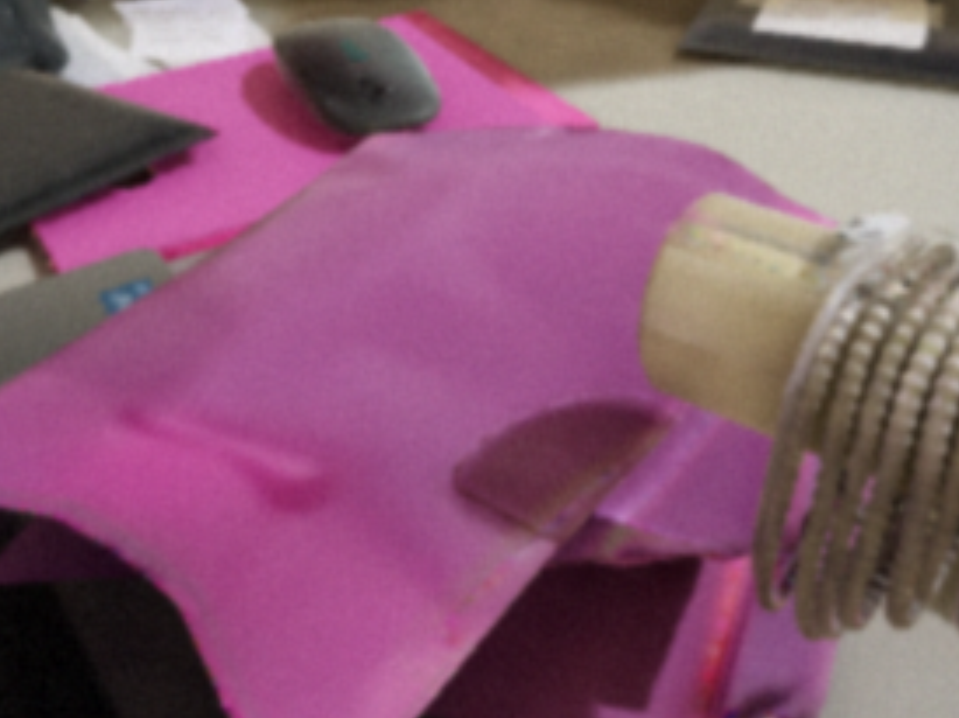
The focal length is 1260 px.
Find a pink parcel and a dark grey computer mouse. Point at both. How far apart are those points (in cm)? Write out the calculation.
Pink parcel: pixel (278, 450), depth ≈ 24.7 cm
Dark grey computer mouse: pixel (320, 64), depth ≈ 54.1 cm
Difference in the image plane ≈ 10.5 cm
Depth difference = 54.1 - 24.7 = 29.4 cm
Total distance = √(difference in the image plane² + depth difference²) = √(10.5² + 29.4²) = 31.2 cm
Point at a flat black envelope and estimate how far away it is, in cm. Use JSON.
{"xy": [845, 8], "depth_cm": 61.7}
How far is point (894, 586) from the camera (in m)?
0.211
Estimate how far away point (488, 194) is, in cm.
33.1
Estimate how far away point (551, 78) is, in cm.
58.6
